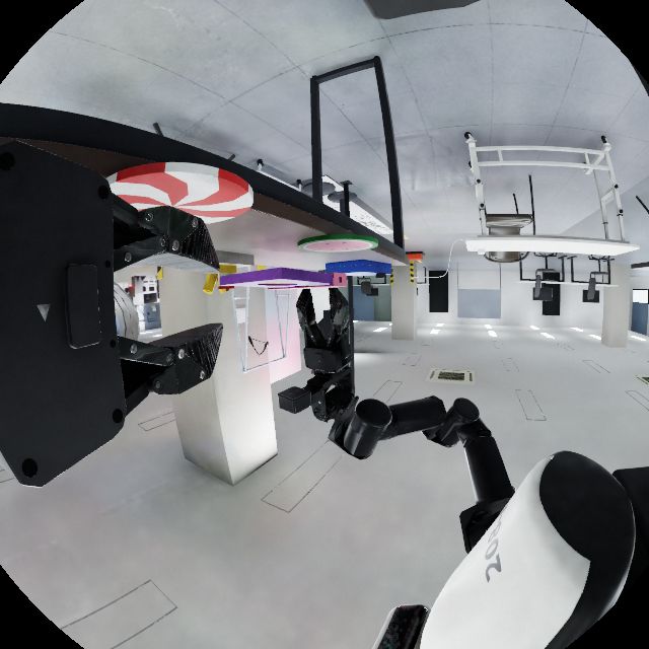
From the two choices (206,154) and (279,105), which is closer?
(206,154)

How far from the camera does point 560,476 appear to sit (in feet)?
0.551

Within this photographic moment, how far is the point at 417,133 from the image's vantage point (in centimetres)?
135.4

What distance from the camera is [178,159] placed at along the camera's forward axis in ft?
0.563

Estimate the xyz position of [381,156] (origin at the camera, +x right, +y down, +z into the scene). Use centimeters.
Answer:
(41.1, -120.5, 171.8)

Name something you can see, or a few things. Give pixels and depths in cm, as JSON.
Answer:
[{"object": "blue box", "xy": [374, 269], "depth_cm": 73.7}, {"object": "plinth", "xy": [234, 260], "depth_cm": 48.7}, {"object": "watermelon disc", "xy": [338, 245], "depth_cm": 43.7}]

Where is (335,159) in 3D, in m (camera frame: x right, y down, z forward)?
(0.078, -1.202, 1.785)

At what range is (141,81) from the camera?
67.7 cm

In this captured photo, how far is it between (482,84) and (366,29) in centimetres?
61.1

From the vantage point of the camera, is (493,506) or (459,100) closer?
(493,506)

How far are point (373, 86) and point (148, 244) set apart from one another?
1.404 metres

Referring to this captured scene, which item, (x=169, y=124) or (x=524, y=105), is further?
(x=169, y=124)

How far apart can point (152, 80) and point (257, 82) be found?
1.569 feet

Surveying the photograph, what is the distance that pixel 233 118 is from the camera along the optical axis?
1153 millimetres

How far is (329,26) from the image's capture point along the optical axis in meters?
0.579

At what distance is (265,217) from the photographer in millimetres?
273

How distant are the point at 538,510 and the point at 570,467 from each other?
0.262ft

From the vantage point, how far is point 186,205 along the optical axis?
18.6 cm
